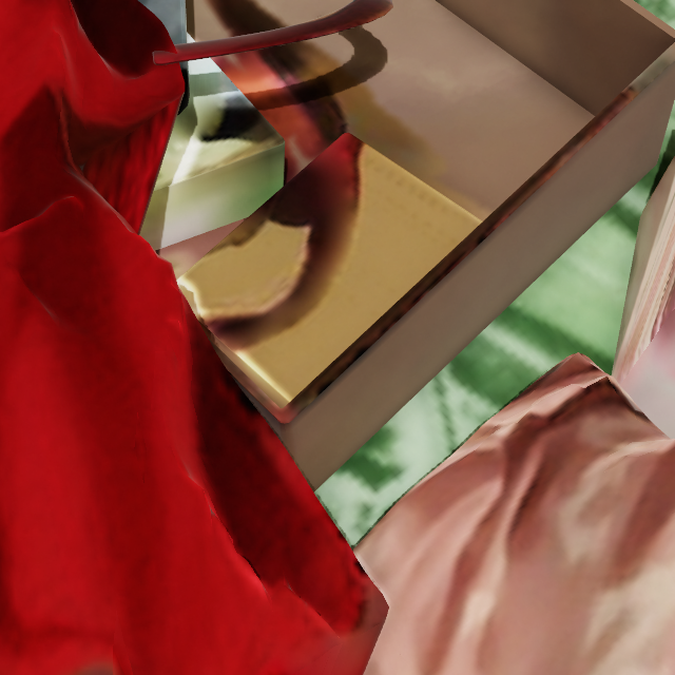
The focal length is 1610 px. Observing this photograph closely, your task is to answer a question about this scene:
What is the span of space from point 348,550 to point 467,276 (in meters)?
0.102

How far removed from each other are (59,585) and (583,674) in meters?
0.154

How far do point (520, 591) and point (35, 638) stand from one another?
5.73 inches

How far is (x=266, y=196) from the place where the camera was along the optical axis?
58.2 centimetres

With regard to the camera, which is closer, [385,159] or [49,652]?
[49,652]

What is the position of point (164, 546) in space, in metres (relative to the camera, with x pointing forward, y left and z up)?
(0.449, 0.048, -0.059)

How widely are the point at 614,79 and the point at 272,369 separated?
0.164 meters

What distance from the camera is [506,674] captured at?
1.575 ft

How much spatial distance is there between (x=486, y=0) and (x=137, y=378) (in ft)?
0.772

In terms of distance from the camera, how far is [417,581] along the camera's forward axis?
488 mm

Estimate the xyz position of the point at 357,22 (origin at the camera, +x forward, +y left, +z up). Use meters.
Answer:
(0.517, -0.006, 0.101)

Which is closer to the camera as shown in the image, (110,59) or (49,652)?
(49,652)

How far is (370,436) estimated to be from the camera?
555mm

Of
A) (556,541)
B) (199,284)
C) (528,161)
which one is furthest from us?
(528,161)

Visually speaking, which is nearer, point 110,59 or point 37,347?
point 37,347

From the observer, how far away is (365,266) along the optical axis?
0.568 metres

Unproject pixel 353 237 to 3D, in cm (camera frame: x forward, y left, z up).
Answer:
(57.3, -0.6, 3.6)

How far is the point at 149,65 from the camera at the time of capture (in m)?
0.511

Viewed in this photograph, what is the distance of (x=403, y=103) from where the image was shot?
61.4cm

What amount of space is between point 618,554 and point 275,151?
186 millimetres

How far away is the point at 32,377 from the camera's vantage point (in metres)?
0.448

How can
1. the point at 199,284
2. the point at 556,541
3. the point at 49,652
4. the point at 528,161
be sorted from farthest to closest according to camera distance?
1. the point at 528,161
2. the point at 199,284
3. the point at 556,541
4. the point at 49,652

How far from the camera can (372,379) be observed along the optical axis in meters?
0.508
